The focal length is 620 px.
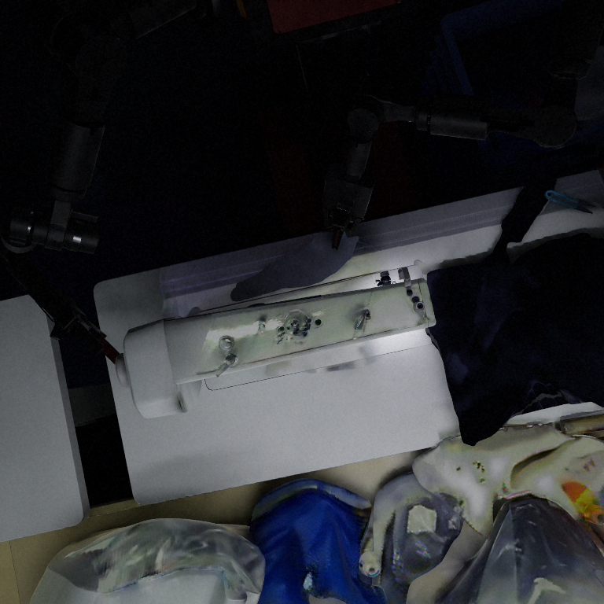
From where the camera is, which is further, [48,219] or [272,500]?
[272,500]

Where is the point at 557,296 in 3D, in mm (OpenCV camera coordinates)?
(544, -13, 1312)

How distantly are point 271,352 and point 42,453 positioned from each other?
25.77 inches

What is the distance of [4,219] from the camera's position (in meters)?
1.179

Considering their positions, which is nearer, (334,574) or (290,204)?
(334,574)

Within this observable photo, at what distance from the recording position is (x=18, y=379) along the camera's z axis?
144.9 centimetres

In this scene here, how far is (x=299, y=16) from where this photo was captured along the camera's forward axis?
1.068 metres

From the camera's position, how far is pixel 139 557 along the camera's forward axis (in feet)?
3.920

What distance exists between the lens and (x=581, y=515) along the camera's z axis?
1.316m

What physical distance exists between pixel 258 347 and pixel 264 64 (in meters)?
1.346

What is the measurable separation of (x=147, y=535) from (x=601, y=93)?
151.6 centimetres

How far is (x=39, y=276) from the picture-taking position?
1.324 metres

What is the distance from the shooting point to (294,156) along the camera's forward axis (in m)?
2.177

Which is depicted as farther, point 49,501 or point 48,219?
point 49,501

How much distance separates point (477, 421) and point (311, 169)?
3.792ft

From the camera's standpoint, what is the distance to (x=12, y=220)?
106.2 centimetres

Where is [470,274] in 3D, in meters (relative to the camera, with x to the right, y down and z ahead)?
(0.371, -0.060, 1.356)
